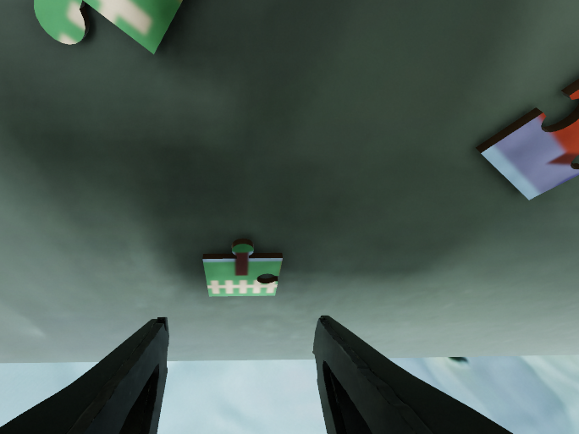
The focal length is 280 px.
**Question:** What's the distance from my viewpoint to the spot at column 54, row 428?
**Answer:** 3.6 cm

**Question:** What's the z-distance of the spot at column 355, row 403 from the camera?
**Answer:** 6.5 cm

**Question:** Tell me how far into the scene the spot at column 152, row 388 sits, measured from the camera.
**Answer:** 7.3 cm

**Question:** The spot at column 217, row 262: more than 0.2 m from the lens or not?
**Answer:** No

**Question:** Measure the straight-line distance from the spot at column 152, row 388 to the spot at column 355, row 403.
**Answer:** 5.5 cm

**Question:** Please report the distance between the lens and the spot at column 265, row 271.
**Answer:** 11.1 cm

